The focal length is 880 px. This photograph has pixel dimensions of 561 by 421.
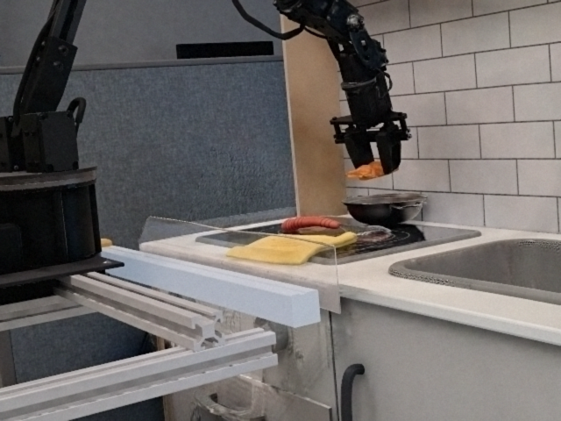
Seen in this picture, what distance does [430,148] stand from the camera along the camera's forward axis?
1005 millimetres

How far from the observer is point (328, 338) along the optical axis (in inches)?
29.42

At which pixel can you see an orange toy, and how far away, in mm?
(374, 171), 984 mm

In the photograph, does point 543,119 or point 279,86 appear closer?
point 543,119

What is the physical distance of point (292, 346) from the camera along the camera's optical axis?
0.798 meters

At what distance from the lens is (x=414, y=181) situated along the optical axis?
103.7cm

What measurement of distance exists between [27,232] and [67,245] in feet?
0.105

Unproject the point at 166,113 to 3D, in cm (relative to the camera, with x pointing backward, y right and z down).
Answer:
(-122.5, -15.8, -13.5)

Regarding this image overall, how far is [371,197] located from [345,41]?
0.629 feet

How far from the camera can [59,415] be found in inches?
17.83

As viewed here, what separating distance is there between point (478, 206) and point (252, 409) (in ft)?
1.067

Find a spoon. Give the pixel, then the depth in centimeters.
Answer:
(307,223), 98.0 centimeters

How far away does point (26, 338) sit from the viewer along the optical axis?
1116 millimetres

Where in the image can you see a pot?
(364,205)

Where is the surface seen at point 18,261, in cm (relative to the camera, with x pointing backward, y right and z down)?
(-68.1, -20.2, 4.0)

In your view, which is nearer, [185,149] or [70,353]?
[70,353]

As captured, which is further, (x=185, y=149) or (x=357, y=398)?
(x=185, y=149)

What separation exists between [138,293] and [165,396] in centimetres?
50.1

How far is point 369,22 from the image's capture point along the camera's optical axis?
1068 mm

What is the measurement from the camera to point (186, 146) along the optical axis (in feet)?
4.069
